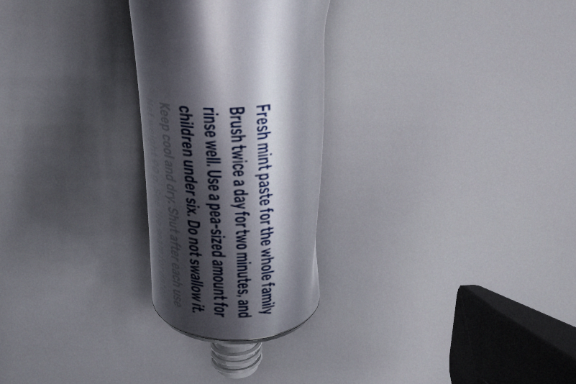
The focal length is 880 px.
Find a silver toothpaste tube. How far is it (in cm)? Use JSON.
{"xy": [208, 60], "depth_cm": 14.3}
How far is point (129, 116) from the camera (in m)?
0.180
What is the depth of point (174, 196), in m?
0.154
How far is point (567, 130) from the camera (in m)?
0.182
